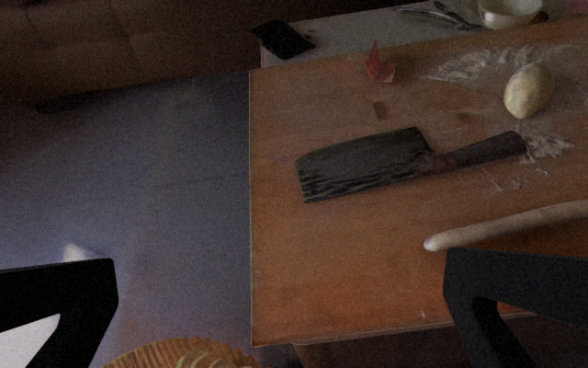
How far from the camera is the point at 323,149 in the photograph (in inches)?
19.46

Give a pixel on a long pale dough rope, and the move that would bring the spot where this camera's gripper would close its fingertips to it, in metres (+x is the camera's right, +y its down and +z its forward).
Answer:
[579,214], offset (0.309, 0.008, 0.271)

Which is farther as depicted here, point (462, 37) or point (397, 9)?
point (397, 9)

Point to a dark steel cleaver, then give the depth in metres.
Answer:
[346, 168], 0.462 metres

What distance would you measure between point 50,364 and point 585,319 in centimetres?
9.7

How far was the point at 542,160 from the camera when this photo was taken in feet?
1.433

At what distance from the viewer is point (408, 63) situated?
60.2cm

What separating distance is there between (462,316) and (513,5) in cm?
82.3

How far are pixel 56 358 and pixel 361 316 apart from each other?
12.32 inches

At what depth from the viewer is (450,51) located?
1.999ft

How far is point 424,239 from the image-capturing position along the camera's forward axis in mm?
388

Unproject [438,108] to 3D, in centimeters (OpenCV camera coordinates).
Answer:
(22.2, -11.6, 52.0)

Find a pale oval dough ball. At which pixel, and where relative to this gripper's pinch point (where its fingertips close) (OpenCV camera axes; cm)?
(537, 82), offset (34.4, -16.7, 38.2)

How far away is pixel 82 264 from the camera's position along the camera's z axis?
0.077 meters

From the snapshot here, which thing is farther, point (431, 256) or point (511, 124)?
point (511, 124)

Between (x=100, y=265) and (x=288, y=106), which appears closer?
(x=100, y=265)

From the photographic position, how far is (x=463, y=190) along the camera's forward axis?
422mm

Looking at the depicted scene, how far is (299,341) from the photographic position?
1.156 ft

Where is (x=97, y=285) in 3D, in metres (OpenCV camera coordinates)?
(-0.048, 0.025, 0.084)

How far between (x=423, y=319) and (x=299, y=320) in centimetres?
12.3
